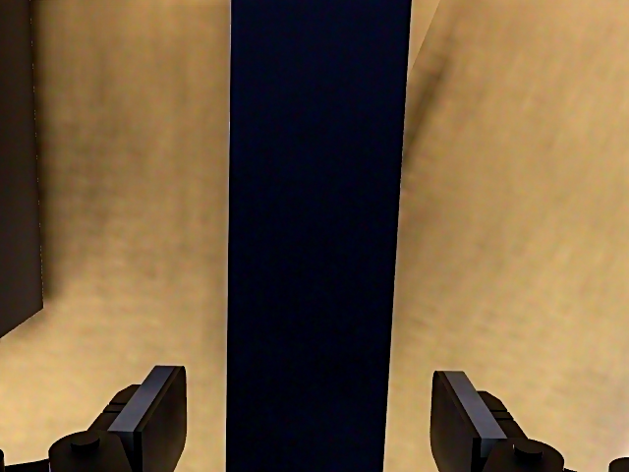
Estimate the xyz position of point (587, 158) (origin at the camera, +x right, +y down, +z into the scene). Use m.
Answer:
(0.090, -0.025, 0.197)

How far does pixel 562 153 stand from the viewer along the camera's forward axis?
0.197 metres

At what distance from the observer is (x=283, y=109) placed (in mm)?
116

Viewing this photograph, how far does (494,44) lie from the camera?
191mm

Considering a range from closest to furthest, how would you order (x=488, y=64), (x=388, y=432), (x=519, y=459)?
(x=519, y=459) → (x=488, y=64) → (x=388, y=432)

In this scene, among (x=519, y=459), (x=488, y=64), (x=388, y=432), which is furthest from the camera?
(x=388, y=432)

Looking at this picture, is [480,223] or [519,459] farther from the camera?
[480,223]

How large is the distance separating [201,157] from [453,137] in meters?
0.082

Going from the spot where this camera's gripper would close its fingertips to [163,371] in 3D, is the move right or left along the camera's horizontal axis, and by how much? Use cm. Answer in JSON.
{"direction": "left", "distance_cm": 3.5}

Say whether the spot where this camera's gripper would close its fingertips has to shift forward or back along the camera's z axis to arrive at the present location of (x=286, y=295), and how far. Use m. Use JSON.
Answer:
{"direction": "back", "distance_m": 0.028}

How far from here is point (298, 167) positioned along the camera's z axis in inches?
4.66

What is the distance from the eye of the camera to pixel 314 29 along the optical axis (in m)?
0.114

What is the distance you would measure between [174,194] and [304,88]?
9.3 cm

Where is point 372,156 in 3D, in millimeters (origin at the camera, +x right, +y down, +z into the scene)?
(12, -16, 118)

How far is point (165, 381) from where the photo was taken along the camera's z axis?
0.137 metres

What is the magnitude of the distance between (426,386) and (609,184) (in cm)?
9.2

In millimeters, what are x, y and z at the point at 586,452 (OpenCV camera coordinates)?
(97, 78, 214)

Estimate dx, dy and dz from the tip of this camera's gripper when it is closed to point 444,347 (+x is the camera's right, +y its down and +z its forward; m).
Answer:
(0.047, -0.004, 0.057)

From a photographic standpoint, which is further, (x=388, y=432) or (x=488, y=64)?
(x=388, y=432)

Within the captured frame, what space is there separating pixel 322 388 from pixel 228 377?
0.79 inches

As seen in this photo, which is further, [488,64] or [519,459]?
[488,64]

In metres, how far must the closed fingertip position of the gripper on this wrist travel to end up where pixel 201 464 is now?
0.082

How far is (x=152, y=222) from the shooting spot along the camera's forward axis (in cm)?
19.8

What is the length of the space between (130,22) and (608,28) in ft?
0.496

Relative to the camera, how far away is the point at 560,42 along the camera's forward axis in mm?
191

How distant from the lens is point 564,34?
19.1cm

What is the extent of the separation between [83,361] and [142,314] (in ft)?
0.089
